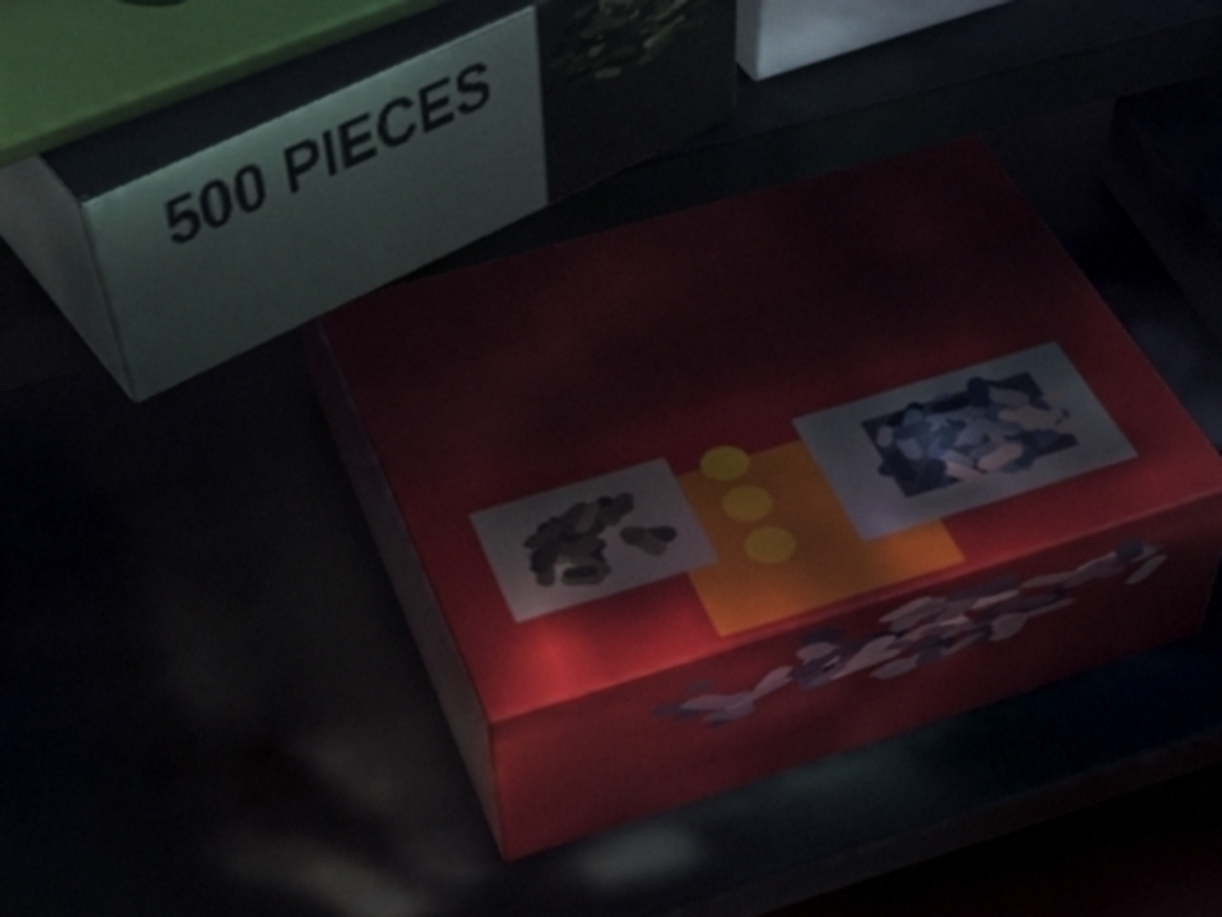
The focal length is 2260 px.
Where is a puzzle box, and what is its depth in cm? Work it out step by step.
Location: (191, 274)
Edge pixels: (48, 292), (736, 36)
Apparent size = sqrt((736 - 48)^2 + (292 - 36)^2) = 734 px
Physical size: about 16.5 cm
Depth = focal length * physical size / apparent size = 2260 * 16.5 / 734 = 50.8 cm
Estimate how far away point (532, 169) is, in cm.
50.9
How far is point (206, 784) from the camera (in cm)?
65.7
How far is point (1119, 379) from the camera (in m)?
0.66
